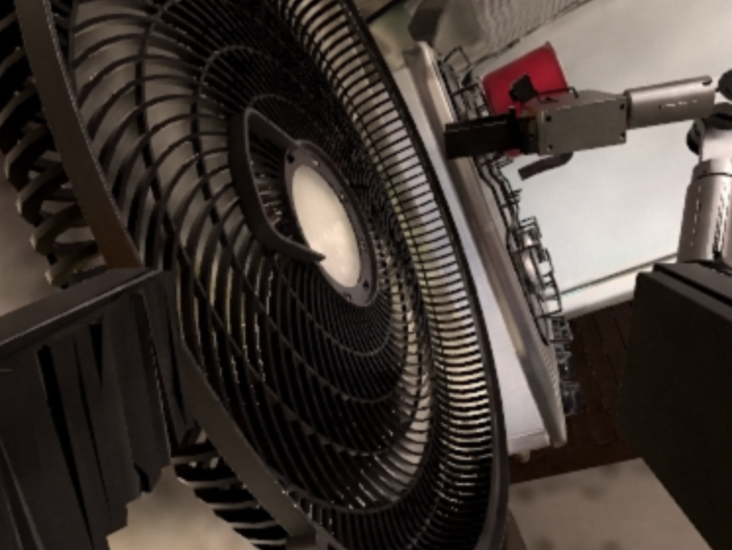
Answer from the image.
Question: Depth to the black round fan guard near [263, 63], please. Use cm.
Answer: ~37.2 cm

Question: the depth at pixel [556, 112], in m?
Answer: ~0.478 m

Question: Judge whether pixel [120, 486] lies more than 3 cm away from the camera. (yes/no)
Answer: Yes

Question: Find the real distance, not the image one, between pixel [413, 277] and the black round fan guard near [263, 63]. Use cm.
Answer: ~26.6 cm

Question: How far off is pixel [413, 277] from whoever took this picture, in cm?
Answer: ~54.6 cm

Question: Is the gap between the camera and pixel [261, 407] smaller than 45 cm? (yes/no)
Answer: Yes

